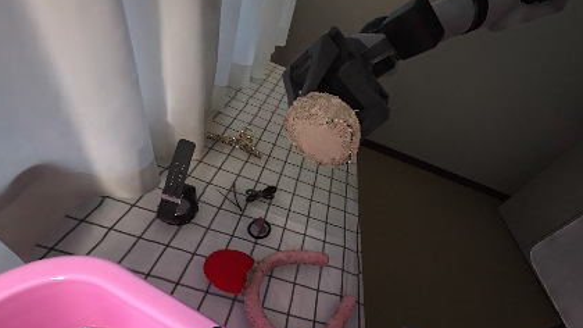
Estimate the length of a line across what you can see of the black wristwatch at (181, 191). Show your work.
Physical size ~ 12.4 cm
Endpoints: (173, 225), (194, 142)
Size in pixels = sqrt((194 - 173)**2 + (225 - 142)**2) = 86 px
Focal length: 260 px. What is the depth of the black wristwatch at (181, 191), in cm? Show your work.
Depth = focal length * physical size / size in pixels = 260 * 12.4 / 86 = 37.5 cm
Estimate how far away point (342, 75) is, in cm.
26.9
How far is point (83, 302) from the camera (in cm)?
16.9
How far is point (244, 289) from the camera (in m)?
0.344
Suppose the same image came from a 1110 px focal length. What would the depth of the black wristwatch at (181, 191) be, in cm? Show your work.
Depth = focal length * physical size / size in pixels = 1110 * 12.4 / 86 = 160.0 cm
